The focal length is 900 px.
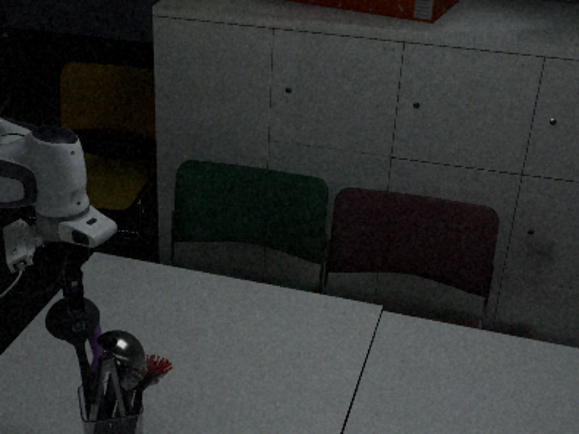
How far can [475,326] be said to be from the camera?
8.462ft

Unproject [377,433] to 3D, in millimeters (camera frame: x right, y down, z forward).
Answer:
(170, 420, 1750)

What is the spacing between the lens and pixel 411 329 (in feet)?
6.764

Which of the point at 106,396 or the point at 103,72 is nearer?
the point at 106,396

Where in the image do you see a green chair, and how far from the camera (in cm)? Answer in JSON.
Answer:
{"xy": [290, 222], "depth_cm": 272.3}

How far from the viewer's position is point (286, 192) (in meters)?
2.687

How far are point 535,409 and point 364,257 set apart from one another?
36.07 inches

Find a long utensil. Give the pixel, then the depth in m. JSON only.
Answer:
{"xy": [109, 359], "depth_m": 1.400}

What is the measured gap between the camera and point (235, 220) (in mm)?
2782

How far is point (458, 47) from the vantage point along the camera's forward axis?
263.9cm

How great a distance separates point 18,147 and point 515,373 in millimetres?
1149

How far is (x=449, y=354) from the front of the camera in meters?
1.986

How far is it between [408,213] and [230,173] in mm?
544

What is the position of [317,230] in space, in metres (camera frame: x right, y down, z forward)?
(0.082, 0.042, 2.697)

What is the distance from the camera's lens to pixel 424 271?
267.1 centimetres

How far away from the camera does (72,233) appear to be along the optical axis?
4.659 feet

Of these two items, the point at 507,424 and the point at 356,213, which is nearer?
the point at 507,424

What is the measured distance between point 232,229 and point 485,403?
1168 millimetres
